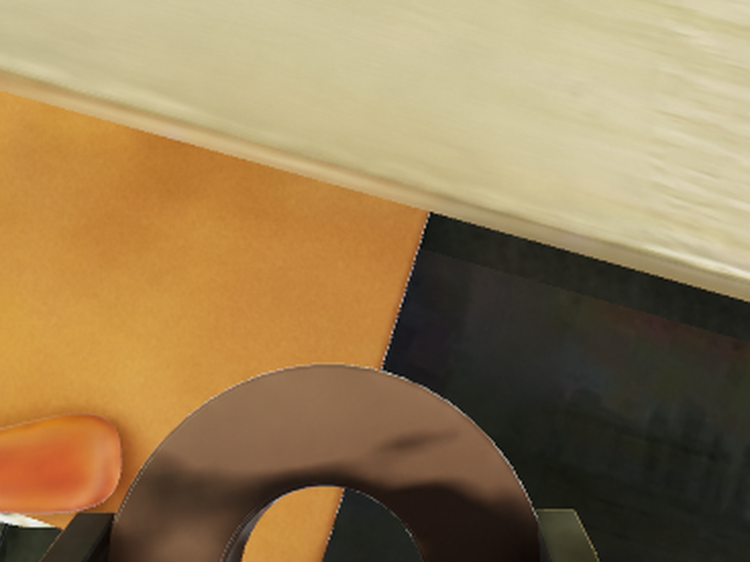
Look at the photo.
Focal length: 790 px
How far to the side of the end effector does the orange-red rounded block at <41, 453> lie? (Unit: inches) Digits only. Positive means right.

-6.5

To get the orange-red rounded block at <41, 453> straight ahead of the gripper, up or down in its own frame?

down

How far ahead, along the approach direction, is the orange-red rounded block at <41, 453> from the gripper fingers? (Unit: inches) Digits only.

9.7

